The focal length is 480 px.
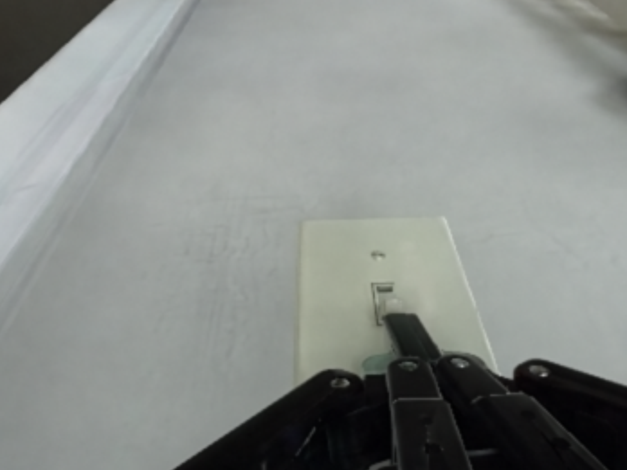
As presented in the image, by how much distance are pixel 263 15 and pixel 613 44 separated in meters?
0.363

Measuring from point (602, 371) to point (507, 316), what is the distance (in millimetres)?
41

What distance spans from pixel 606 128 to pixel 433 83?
0.133m

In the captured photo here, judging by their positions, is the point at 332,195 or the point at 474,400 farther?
the point at 332,195

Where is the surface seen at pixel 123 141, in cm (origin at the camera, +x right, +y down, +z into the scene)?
(-12.7, -6.3, 32.3)

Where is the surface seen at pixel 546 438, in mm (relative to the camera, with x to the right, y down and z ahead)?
(42, 37, 85)

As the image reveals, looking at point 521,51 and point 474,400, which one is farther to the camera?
point 521,51

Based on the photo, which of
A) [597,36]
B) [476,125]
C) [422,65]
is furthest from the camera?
[597,36]

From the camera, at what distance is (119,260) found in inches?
9.27

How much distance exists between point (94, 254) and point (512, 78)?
35.2cm

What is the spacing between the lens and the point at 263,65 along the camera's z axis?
0.424m

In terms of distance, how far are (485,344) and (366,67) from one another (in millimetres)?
303

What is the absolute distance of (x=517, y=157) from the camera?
30.5cm

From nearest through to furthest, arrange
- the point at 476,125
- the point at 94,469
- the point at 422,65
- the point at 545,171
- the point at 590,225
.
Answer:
the point at 94,469, the point at 590,225, the point at 545,171, the point at 476,125, the point at 422,65

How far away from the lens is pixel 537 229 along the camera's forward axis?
25.1 centimetres

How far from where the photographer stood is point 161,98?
374mm

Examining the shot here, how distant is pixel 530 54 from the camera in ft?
1.451

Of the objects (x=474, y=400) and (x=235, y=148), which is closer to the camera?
(x=474, y=400)

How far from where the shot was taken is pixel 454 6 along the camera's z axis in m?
0.562

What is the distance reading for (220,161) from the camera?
30.4 centimetres

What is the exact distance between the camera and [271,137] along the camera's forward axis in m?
0.326

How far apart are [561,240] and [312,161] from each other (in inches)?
5.91

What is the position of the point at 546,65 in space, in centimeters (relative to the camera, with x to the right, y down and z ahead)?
(20.9, -15.2, 42.2)
